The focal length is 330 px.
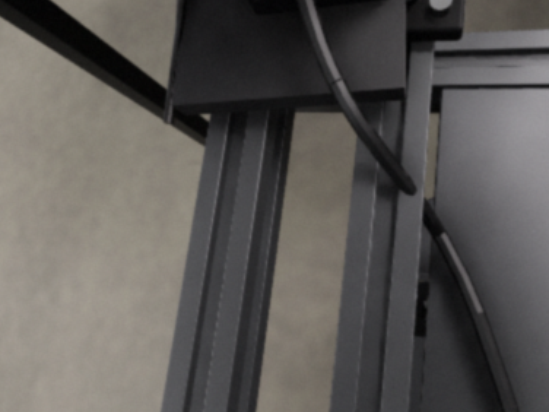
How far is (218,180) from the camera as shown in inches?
6.44

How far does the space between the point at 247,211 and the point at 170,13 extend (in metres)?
1.38

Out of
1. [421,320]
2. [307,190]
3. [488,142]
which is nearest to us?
[488,142]

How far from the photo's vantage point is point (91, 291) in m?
1.20

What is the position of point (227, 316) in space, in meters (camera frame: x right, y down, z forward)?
(-0.016, 0.047, 0.147)

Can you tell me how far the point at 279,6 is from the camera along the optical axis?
148 millimetres

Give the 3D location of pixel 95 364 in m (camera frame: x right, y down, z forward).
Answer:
(-0.494, 0.482, 1.133)

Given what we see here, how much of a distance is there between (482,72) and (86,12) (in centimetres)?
165.0

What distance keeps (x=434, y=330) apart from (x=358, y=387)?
1.67 inches

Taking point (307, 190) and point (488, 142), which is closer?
point (488, 142)

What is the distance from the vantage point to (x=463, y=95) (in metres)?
0.15

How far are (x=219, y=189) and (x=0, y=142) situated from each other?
1.63 m

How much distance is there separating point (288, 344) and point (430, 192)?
56.1 cm

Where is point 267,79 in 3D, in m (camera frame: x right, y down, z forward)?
(0.002, -0.052, 0.146)

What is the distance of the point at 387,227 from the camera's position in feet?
0.43

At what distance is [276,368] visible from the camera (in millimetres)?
896

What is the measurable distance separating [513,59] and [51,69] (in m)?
1.65

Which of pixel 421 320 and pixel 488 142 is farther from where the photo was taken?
pixel 421 320

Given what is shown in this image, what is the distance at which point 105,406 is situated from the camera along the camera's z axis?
42.80 inches

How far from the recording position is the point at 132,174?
4.056 ft

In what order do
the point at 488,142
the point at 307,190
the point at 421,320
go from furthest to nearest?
1. the point at 307,190
2. the point at 421,320
3. the point at 488,142

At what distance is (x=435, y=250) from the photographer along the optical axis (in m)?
0.14

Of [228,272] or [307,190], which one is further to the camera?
[307,190]
